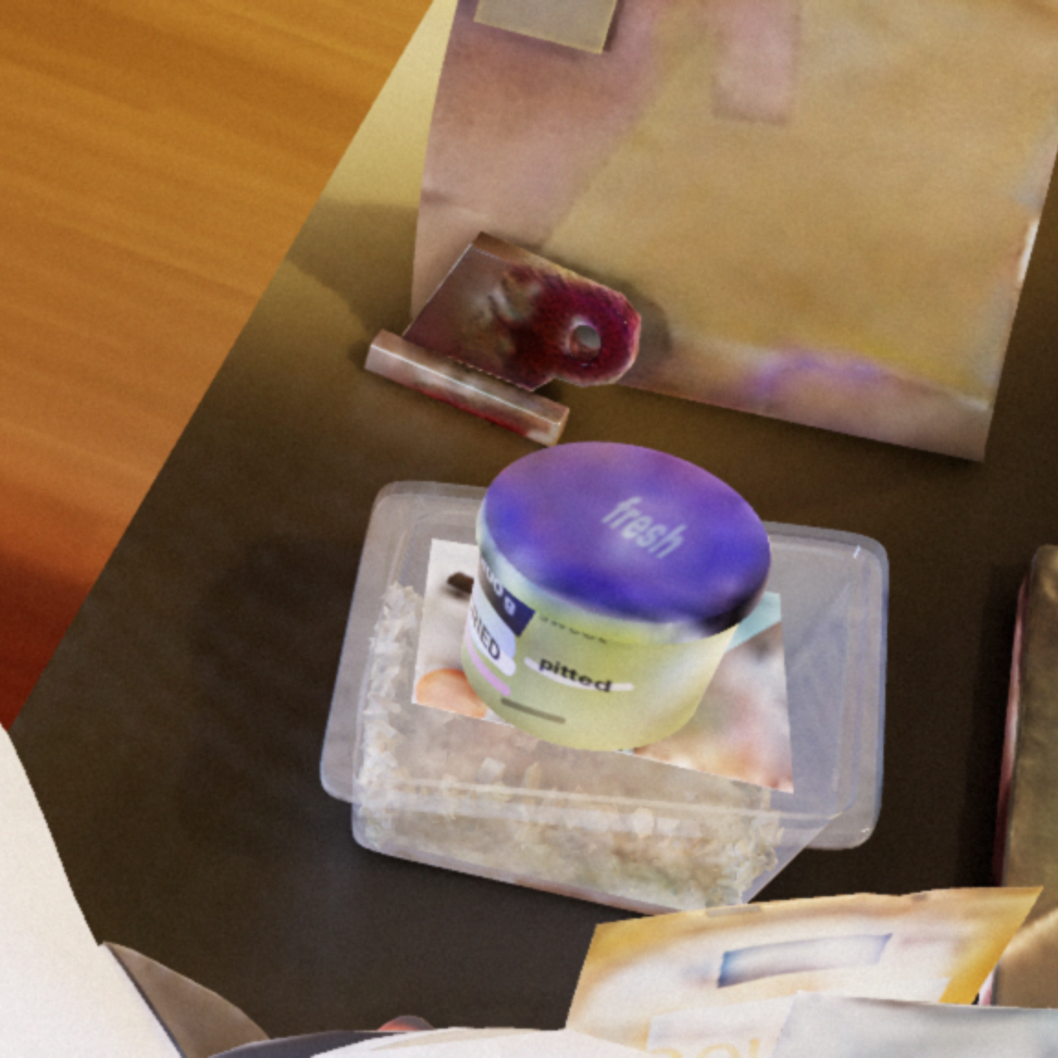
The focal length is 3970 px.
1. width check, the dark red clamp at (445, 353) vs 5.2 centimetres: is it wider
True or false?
true
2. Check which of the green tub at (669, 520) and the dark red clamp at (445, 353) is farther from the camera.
the dark red clamp
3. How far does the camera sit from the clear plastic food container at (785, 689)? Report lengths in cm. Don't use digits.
one hundred thirty-three centimetres
